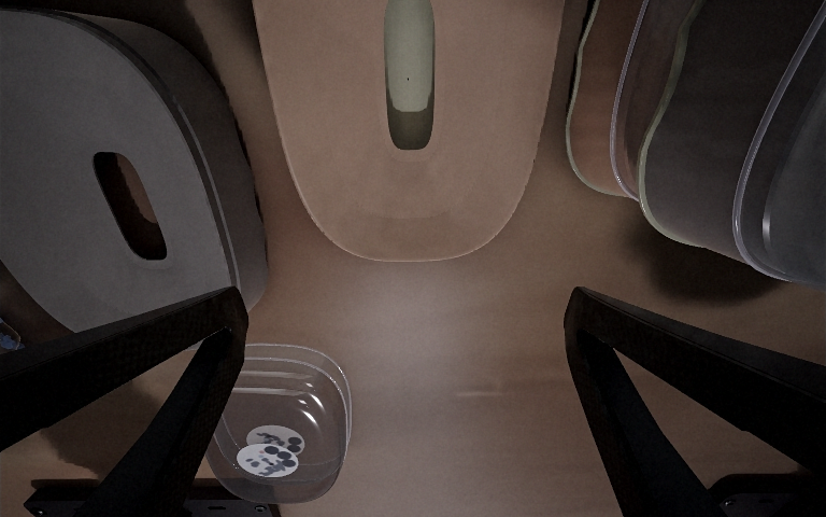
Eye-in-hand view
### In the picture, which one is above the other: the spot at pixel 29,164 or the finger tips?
the spot at pixel 29,164

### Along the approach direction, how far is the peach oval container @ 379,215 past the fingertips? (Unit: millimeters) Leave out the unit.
48

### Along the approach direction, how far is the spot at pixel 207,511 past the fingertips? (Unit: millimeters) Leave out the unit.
49

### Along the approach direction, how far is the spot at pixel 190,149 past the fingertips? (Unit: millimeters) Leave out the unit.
42

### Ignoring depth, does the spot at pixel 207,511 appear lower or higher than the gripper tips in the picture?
lower

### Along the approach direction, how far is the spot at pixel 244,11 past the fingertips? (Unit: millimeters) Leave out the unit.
75

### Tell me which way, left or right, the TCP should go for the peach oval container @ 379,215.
left

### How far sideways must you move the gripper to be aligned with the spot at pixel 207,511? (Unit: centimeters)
17.7 to the left

